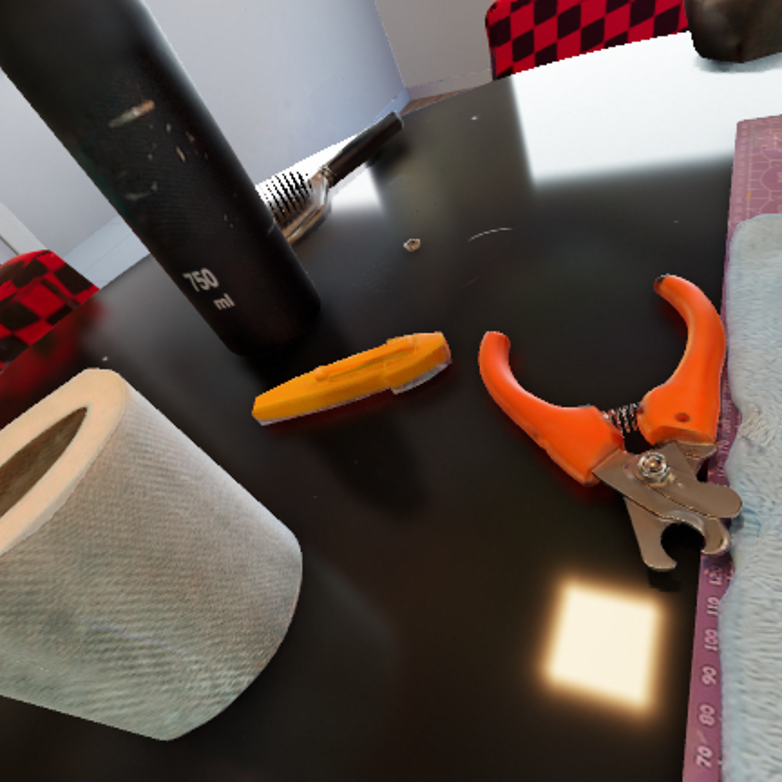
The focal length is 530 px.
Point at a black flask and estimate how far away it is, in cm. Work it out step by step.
Location: (140, 134)
Edges: (103, 195), (209, 109)
Span in pixels = √((209 − 103)² + (195 − 109)²) = 136 px
Physical span ≈ 6.7 cm
Distance from the camera = focal length × physical span ÷ span in pixels = 530 × 6.7 ÷ 136 = 26.1 cm
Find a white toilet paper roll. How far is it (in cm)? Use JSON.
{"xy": [93, 569], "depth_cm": 13.8}
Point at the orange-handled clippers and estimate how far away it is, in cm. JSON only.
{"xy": [652, 502], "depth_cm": 18.2}
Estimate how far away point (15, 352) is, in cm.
47.3
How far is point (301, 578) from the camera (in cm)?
21.5
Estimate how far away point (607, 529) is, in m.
0.192
